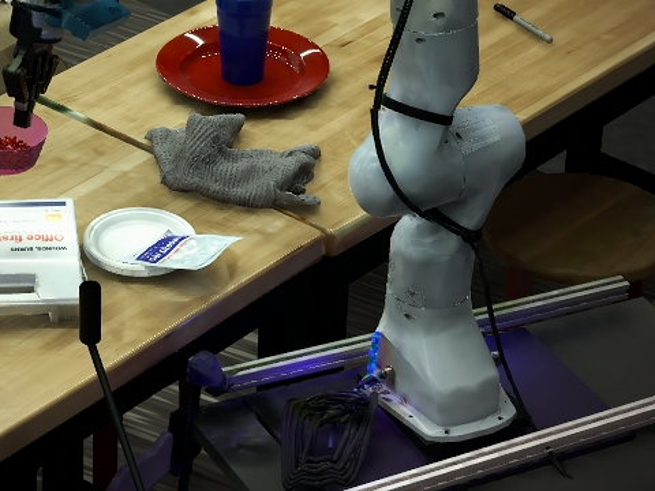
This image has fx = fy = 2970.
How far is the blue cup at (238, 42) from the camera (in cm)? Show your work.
Actual span ~ 7.2 cm
Edge pixels: (218, 42), (267, 42)
Span in the image = 267 - 218 = 49 px
Depth = focal length * actual span / span in the image = 2970 * 7.2 / 49 = 436.4 cm
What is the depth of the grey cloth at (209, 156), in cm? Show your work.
Actual span ~ 23.6 cm
Edge pixels: (151, 149), (313, 169)
Span in the image = sqrt((313 - 151)**2 + (169 - 149)**2) = 163 px
Depth = focal length * actual span / span in the image = 2970 * 23.6 / 163 = 430.0 cm
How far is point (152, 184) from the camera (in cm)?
419.5
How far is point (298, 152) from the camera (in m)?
4.225
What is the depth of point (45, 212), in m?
3.973
